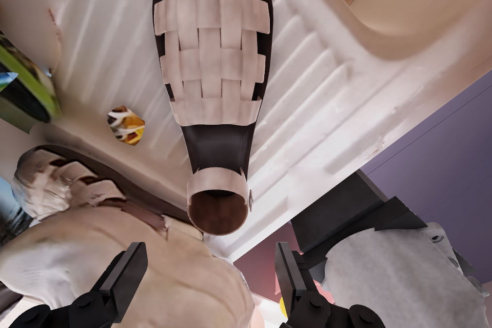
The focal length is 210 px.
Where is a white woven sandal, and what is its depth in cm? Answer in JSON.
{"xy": [212, 27], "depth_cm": 13.8}
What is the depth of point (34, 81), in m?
0.184
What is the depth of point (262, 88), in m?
0.192
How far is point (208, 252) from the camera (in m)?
0.220
